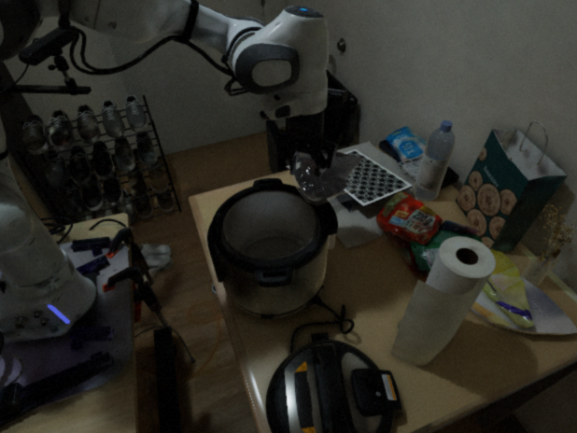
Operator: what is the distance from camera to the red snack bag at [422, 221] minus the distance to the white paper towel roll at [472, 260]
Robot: Around 0.34 m.
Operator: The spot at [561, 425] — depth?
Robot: Around 1.22 m.
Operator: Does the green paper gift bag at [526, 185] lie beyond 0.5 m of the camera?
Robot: Yes.
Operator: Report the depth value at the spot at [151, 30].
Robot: Around 0.58 m.
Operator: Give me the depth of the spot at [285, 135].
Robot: Around 0.84 m.
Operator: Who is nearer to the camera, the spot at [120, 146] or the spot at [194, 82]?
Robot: The spot at [120, 146].
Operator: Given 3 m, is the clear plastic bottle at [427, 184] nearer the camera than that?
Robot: Yes.
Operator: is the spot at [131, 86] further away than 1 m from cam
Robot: Yes.
